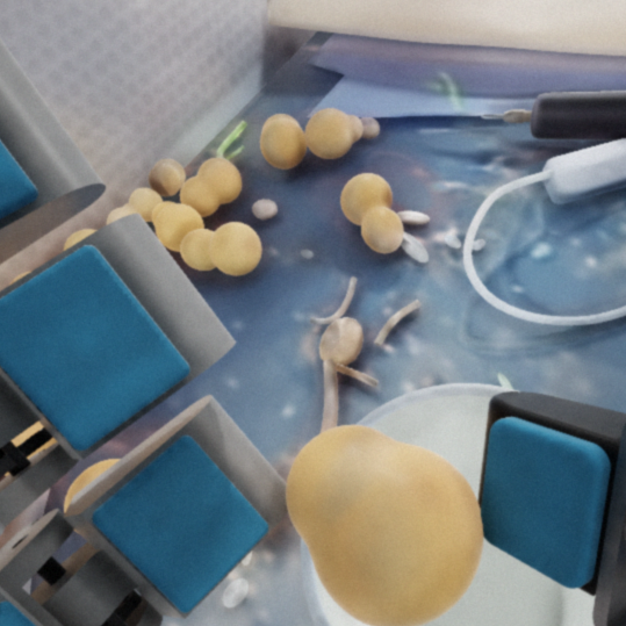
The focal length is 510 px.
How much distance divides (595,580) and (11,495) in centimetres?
8.3

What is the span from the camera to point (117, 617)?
82 mm

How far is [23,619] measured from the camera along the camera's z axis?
6.7cm

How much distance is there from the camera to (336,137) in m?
0.31

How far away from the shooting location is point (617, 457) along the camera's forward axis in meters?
0.07

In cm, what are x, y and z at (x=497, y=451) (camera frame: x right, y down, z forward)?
(3.0, 2.2, 7.8)

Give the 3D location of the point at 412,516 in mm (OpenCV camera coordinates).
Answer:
(15, 30, 73)

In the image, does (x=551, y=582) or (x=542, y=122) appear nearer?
(x=551, y=582)

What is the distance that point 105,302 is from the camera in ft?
0.23

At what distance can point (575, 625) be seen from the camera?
0.13 m

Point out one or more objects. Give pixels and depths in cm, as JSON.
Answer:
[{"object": "dried brown plant", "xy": [337, 349], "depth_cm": 22.9}, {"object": "white charger cable", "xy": [616, 172], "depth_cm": 23.7}]

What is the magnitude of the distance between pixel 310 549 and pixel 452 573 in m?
0.02

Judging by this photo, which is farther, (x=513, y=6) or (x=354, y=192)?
(x=513, y=6)

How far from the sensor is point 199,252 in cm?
27.8

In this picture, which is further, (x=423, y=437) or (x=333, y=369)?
(x=333, y=369)

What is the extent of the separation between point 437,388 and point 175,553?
2.78 inches

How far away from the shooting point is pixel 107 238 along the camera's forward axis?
0.236ft
